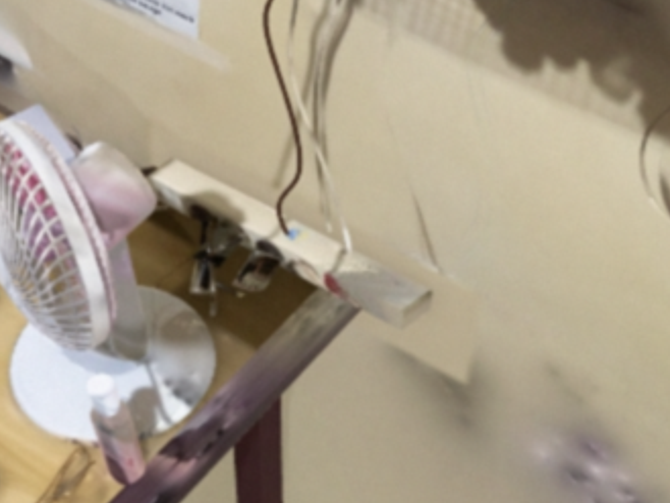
1. Tell me if the white desk fan at (141, 345) is beyond 2 m from the camera.
No.
2. Tell me if the pink bottle at (127, 463) is beyond 2 m from the camera.
No.
3. Tell me if the power strip at (341, 269) is beyond 0.7 m from the camera.
Yes.
4. Tell me if the spot at pixel (58, 227) is beyond 0.71 m from the camera.
Yes.
5. Tell me if the gold framed eyeglasses at (78, 473) is beyond 0.77 m from the camera.
Yes.
6. Tell me if the spot at pixel (353, 304) is beyond 0.7 m from the camera.
Yes.
